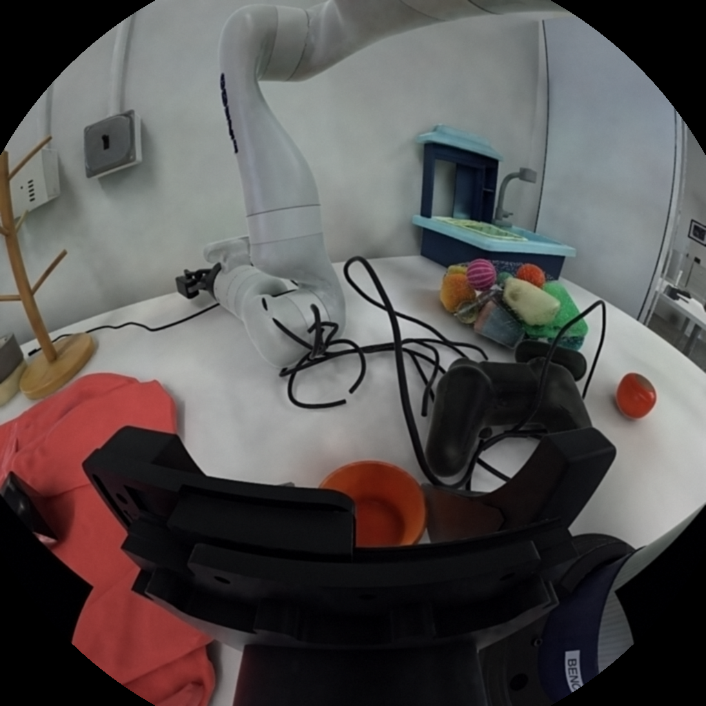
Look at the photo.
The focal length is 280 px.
1. how far away is the surface at column 592, row 283 from the wooden mug tree at column 78, row 346
I need it in inches. Digits only.
47.9
2. What's the z-distance of the surface at column 616, row 197 from the camera, in inches? Digits only.
17.8
3. Do you think the surface at column 235, row 90 or the wooden mug tree at column 78, row 346 is closer to the camera?
surface at column 235, row 90
4. quick q: the surface at column 264, row 274 farther from cam than the surface at column 280, row 342?
Yes.
5. Quick sanity check: the surface at column 592, row 283 more than 20 inches out from the camera?
Yes.
6. How far back from the lens is the surface at column 593, row 544, in inches? Digits only.
4.0
7. Is the surface at column 606, row 183 more than 40 inches from where the picture was taken?
No.
